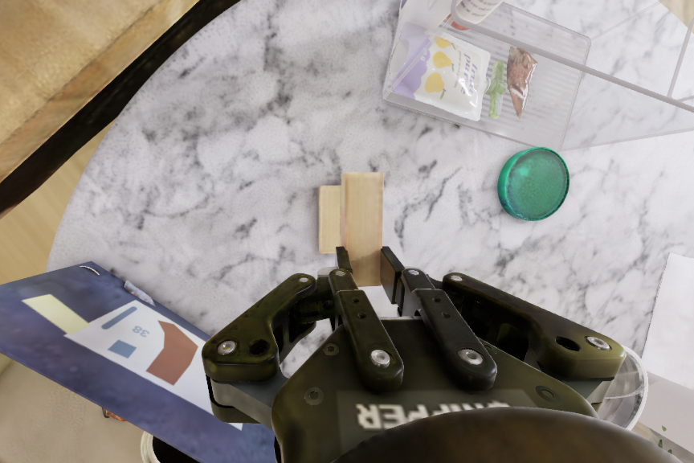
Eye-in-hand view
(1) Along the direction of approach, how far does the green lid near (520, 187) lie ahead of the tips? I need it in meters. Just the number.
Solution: 0.143
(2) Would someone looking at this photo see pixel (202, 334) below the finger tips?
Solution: yes
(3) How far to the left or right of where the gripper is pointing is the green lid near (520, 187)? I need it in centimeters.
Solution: right by 21.9
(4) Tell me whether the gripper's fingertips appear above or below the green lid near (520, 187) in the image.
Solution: below
